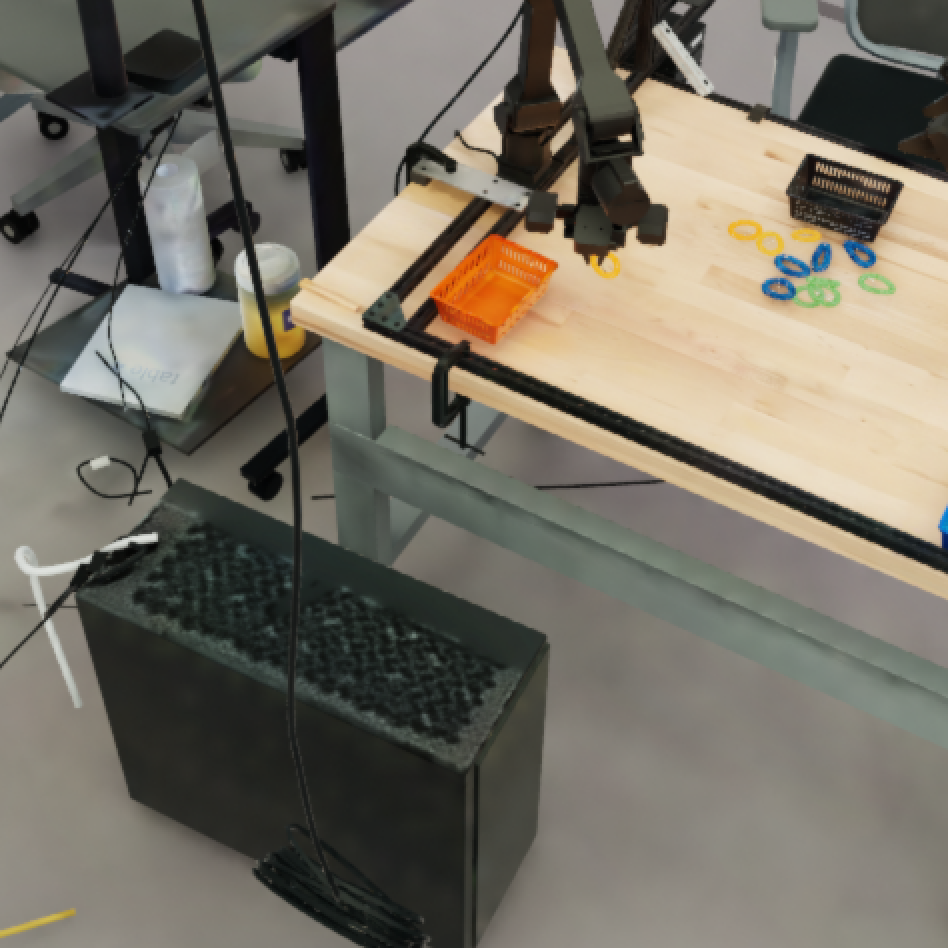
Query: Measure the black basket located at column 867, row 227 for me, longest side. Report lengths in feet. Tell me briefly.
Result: I'd put the black basket located at column 867, row 227 at 0.5 feet.
